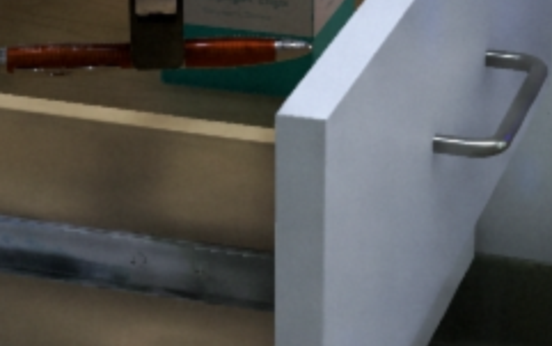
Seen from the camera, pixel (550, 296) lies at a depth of 236.1 cm.
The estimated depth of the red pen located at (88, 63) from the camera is 101.5 cm.
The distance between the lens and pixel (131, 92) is 113.8 cm.
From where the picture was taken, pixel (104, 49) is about 101.6 cm away.
